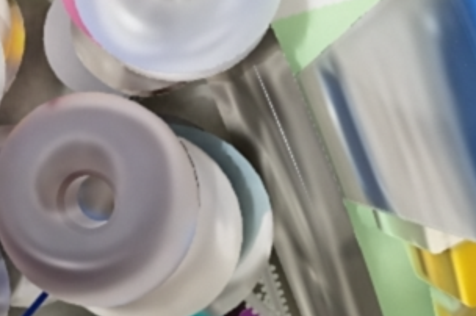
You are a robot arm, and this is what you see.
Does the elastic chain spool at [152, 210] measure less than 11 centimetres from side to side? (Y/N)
Y.
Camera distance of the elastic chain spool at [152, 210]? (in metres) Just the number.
0.100
